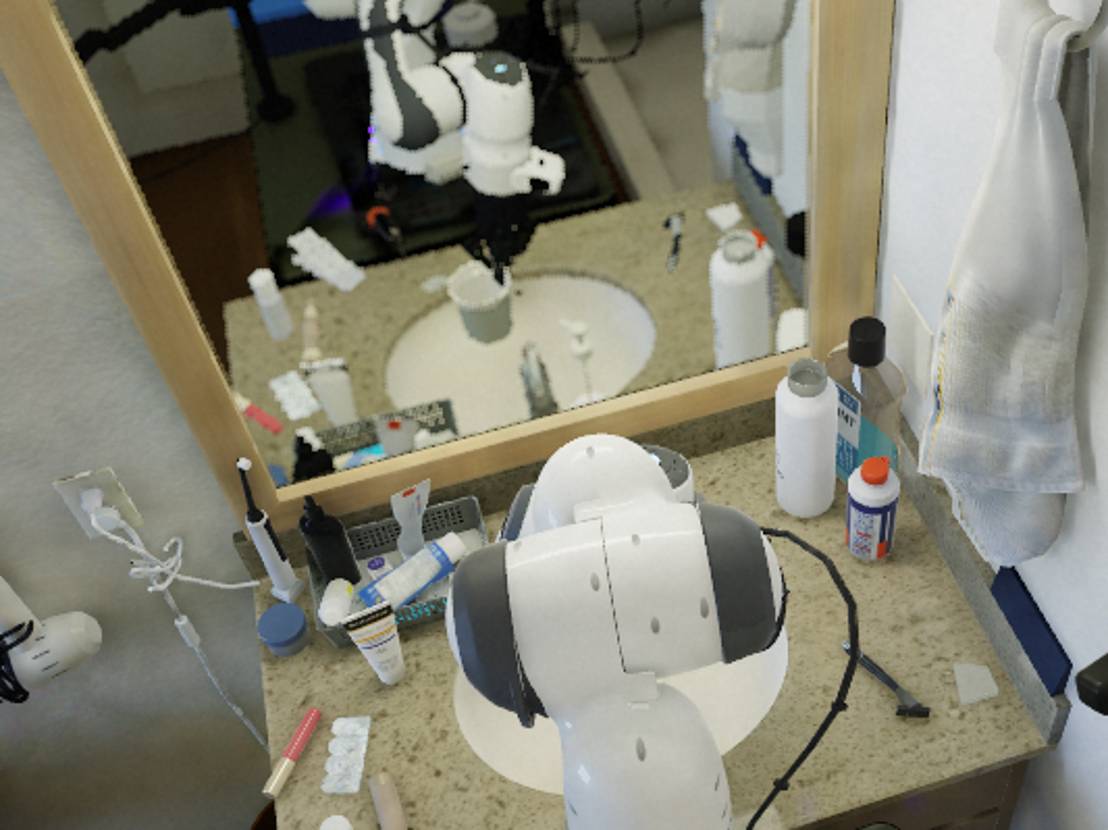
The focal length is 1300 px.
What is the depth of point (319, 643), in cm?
166.3
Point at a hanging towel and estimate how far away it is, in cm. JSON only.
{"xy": [988, 340], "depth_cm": 122.1}
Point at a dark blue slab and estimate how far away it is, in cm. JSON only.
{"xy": [1040, 639], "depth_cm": 145.2}
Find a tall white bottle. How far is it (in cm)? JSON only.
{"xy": [795, 456], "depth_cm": 164.9}
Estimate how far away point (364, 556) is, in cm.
174.1
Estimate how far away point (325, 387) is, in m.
1.549
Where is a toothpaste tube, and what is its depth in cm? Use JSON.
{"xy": [412, 525], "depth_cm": 168.2}
